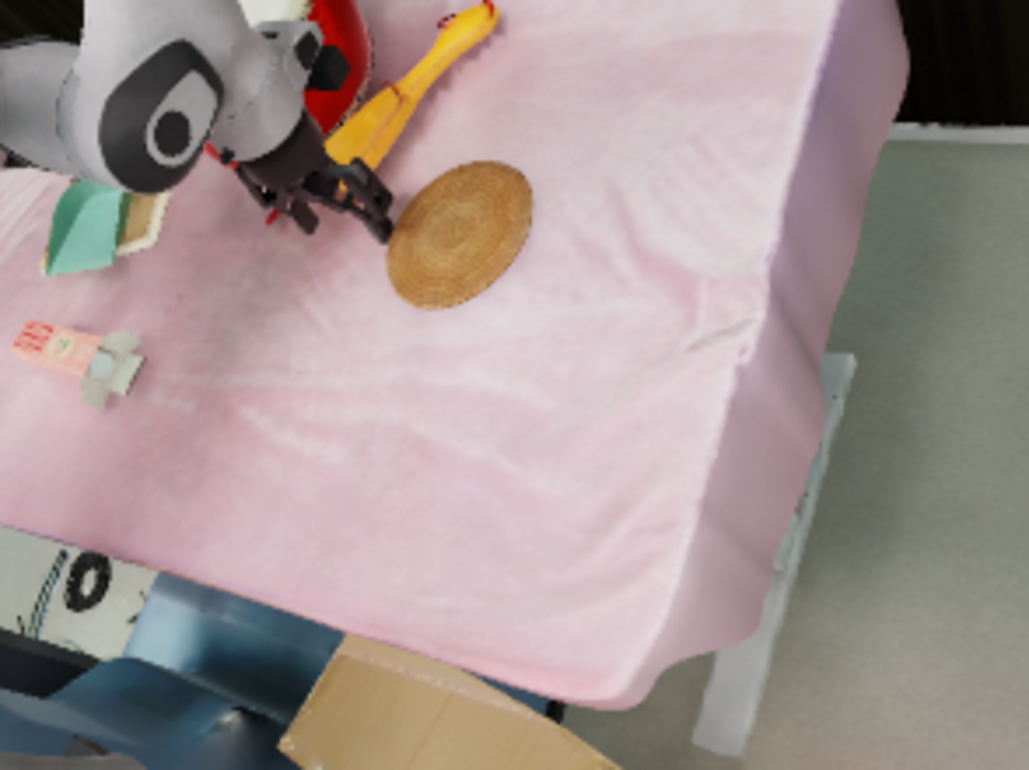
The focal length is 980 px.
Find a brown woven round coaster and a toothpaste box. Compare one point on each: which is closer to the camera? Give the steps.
Brown woven round coaster: pixel (442, 239), depth ~ 89.0 cm
Toothpaste box: pixel (36, 351), depth ~ 112.9 cm
Compare the depths: 89.0 < 112.9
Answer: brown woven round coaster
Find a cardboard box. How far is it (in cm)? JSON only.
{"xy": [421, 761], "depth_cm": 103.8}
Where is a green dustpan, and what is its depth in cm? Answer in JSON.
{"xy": [85, 211], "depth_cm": 123.9}
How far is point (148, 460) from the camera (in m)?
1.00
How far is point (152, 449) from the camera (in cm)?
100.4
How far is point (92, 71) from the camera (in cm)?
67.7
